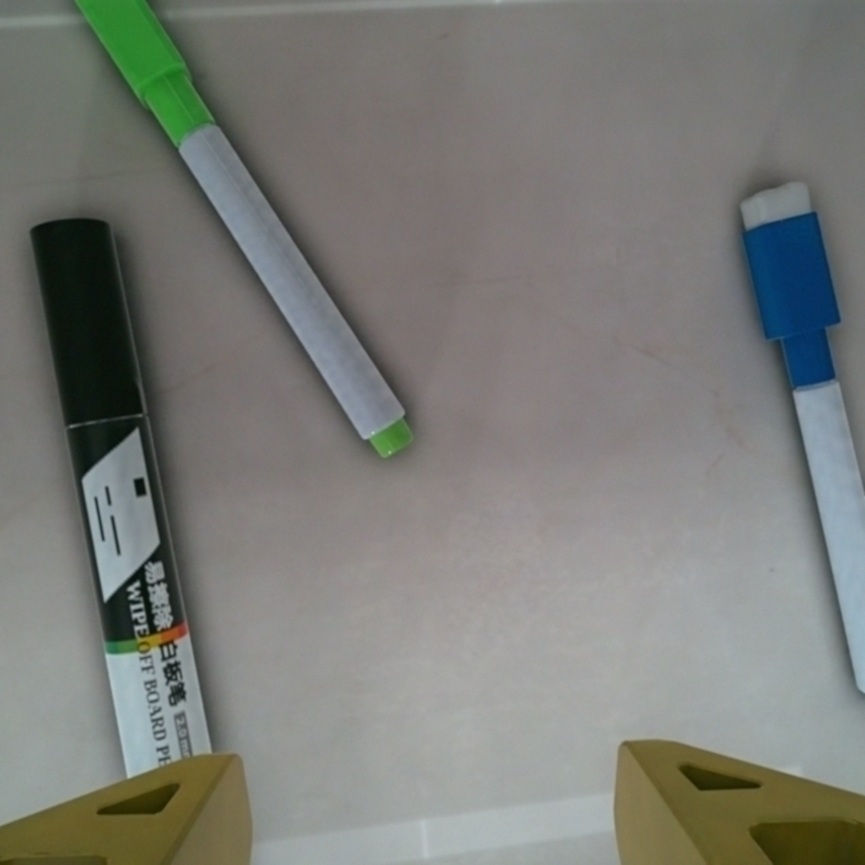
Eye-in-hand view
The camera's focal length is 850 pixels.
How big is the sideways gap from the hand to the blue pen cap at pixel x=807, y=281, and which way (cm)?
Right 7.9 centimeters.
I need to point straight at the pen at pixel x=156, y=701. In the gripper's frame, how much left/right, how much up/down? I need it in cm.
Left 5.1 centimeters and down 3.6 centimeters.
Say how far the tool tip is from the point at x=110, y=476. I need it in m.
0.092 meters.
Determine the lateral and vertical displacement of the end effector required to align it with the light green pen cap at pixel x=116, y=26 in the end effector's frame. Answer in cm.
Left 5.8 centimeters and up 8.0 centimeters.
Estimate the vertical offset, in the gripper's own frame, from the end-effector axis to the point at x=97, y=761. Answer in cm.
Down 5.8 centimeters.
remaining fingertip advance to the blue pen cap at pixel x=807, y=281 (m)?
0.100 meters.
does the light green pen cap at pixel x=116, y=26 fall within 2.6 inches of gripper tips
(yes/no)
No.
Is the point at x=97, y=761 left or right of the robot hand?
Left.
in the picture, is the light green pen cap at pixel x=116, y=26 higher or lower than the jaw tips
Higher.
